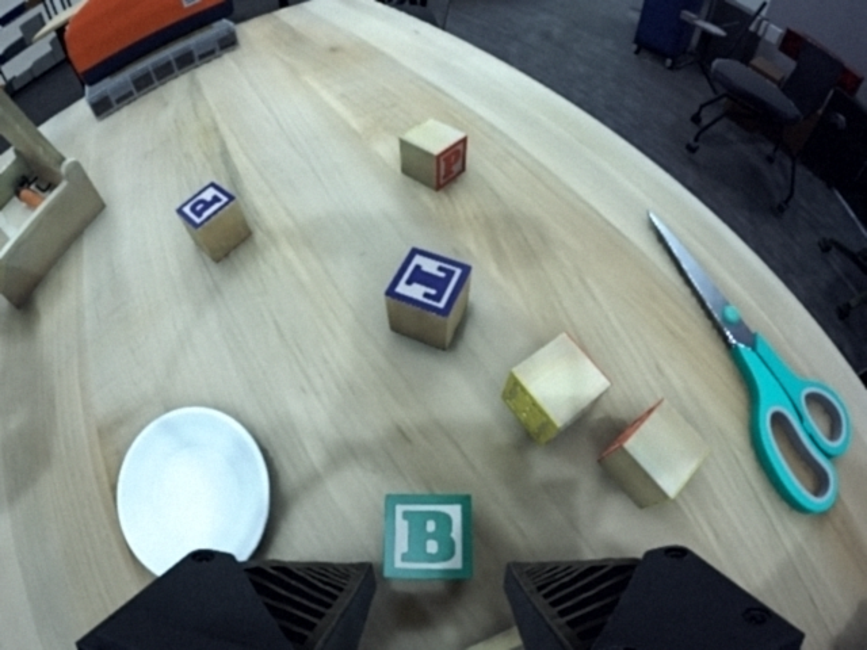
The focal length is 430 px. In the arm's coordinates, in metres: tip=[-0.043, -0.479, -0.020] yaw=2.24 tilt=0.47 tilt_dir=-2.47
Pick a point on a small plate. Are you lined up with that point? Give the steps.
Small plate: at (186, 470)
Where the gripper would land: (438, 558)
Offset right in the picture ~ -0.114 m
Offset up in the picture ~ 0.029 m
Picture right, in the arm's axes = (cos(yaw), sin(yaw)) = (cos(2.24), sin(2.24)) = (-0.620, 0.784)
Picture up, in the arm's axes = (-sin(yaw), cos(yaw)) = (-0.784, -0.620)
Move = offset right * picture right + offset up * picture up = -0.114 * (-0.620, 0.784) + 0.029 * (-0.784, -0.620) = (0.048, -0.107) m
Goal = tip + move = (-0.043, -0.479) + (0.048, -0.107) = (0.005, -0.586) m
Length of the move = sqrt(0.048**2 + (-0.107)**2) = 0.117 m
Lined up (within 0.02 m)? 0.117 >= 0.02, so no
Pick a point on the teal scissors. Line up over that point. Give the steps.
Teal scissors: at (776, 393)
Where the gripper would land: (438, 558)
Offset right in the picture ~ 0.178 m
Offset up in the picture ~ 0.059 m
Picture right, in the arm's axes = (cos(yaw), sin(yaw)) = (cos(2.24), sin(2.24)) = (-0.620, 0.784)
Picture up, in the arm's axes = (-sin(yaw), cos(yaw)) = (-0.784, -0.620)
Move = offset right * picture right + offset up * picture up = 0.178 * (-0.620, 0.784) + 0.059 * (-0.784, -0.620) = (-0.157, 0.103) m
Goal = tip + move = (-0.043, -0.479) + (-0.157, 0.103) = (-0.200, -0.376) m
Length of the move = sqrt((-0.157)**2 + 0.103**2) = 0.188 m
Already lined up (within 0.02 m)? 0.188 >= 0.02, so no
